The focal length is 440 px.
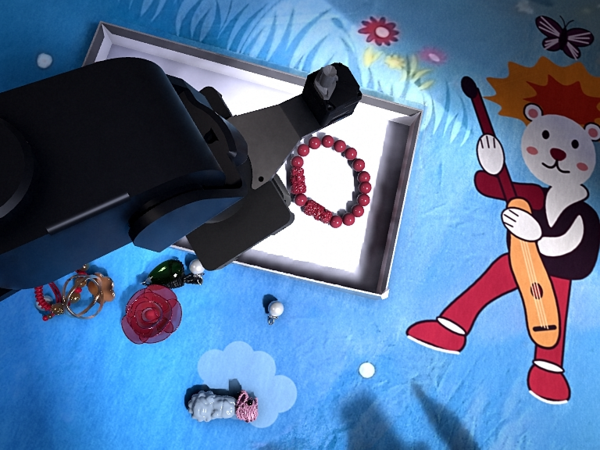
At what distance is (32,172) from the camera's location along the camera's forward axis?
5.76 inches

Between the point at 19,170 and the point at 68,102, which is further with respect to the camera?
the point at 68,102

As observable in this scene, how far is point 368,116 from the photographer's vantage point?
0.429 metres

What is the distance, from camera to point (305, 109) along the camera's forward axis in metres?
0.266

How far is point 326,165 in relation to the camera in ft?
1.360

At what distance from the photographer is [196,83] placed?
420 mm

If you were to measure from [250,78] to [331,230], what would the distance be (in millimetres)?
165

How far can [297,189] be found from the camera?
15.56 inches

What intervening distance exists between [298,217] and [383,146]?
0.362 feet

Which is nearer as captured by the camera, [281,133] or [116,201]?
[116,201]

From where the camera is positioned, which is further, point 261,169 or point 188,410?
point 188,410

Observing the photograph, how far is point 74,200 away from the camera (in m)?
0.156

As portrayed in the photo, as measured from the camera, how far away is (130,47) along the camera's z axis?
41.8 centimetres

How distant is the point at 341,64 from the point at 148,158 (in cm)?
14.0

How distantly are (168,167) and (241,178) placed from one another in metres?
0.055

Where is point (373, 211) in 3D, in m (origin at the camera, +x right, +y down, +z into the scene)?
(0.068, -0.013, 0.409)

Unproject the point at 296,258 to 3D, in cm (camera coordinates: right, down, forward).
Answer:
(-0.3, 3.0, 39.3)
